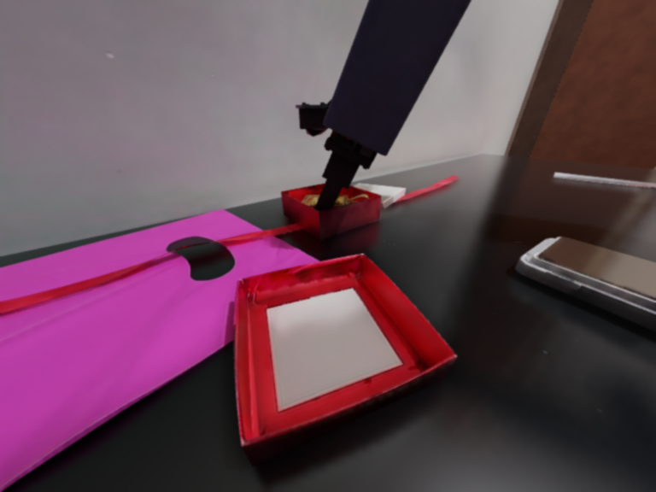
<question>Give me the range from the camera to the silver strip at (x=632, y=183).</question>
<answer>348 mm</answer>
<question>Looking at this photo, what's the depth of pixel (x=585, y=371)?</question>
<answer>96 mm</answer>
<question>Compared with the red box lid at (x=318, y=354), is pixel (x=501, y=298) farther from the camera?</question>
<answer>yes</answer>
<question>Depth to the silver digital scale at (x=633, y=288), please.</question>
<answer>116 mm</answer>
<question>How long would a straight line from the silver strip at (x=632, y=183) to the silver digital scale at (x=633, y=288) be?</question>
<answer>412 mm</answer>
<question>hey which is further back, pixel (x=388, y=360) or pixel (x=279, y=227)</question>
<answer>pixel (x=279, y=227)</answer>
